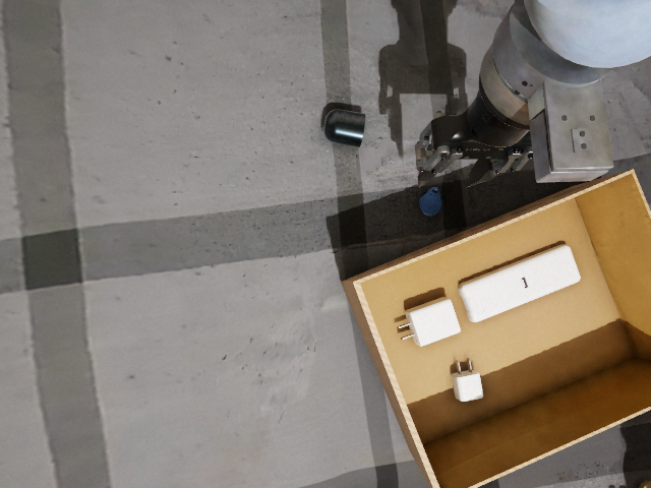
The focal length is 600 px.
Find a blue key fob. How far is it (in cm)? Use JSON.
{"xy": [430, 198], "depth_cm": 67.7}
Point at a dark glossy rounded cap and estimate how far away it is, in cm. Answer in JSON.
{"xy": [344, 122], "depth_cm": 64.0}
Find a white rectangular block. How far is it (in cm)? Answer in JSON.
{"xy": [498, 294], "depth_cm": 67.0}
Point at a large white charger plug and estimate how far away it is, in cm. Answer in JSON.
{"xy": [435, 321], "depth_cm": 64.9}
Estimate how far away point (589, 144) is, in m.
0.370
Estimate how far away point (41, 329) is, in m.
0.625
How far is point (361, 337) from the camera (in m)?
0.673
